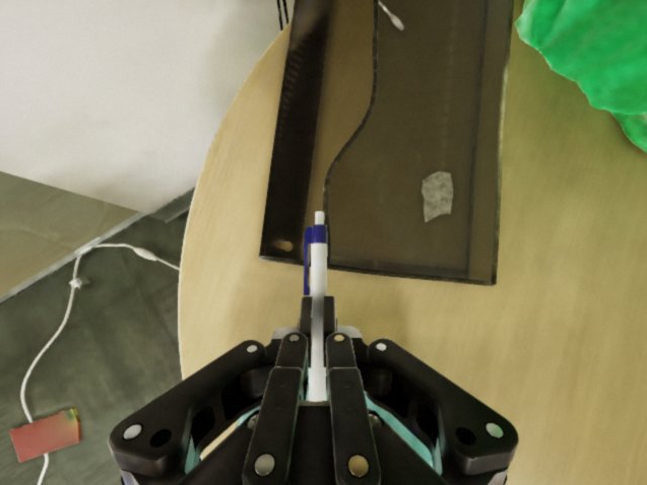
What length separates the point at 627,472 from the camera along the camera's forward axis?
11.00 inches

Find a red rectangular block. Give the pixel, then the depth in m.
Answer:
(42, 442), 0.988 m

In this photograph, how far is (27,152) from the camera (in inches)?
20.70

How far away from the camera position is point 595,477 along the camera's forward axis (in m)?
0.279

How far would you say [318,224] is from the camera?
17.9cm

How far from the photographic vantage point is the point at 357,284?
0.979 feet

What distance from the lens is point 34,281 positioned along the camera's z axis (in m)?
1.038

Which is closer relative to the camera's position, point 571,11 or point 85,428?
point 571,11

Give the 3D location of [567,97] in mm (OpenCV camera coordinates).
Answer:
(259, -154, 311)

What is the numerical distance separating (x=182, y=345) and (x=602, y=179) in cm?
46.5

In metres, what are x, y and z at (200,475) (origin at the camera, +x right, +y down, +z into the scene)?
(-0.034, 0.065, 0.082)

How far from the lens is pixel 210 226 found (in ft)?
1.004

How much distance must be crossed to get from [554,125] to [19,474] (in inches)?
67.47

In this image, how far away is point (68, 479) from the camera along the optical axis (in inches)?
39.05

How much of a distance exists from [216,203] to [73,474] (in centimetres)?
130.3

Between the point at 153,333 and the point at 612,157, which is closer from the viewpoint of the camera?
the point at 612,157

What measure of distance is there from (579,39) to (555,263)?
20.0cm

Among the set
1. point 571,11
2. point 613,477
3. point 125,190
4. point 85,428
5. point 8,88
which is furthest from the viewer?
point 85,428
